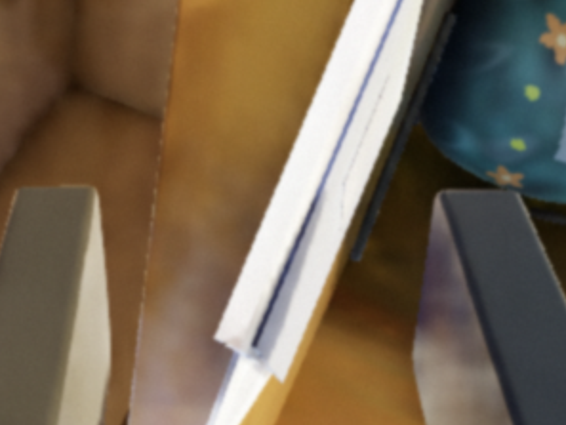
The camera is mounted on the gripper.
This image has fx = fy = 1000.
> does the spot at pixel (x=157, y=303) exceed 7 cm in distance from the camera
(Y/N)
Y
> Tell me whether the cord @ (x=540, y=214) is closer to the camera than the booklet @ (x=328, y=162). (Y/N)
N
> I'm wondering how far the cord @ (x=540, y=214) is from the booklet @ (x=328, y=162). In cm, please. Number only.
32.0
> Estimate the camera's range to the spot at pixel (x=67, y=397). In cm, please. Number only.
6.8
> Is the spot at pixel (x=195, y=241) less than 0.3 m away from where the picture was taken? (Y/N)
Y
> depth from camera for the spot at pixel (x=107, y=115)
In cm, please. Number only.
39.8
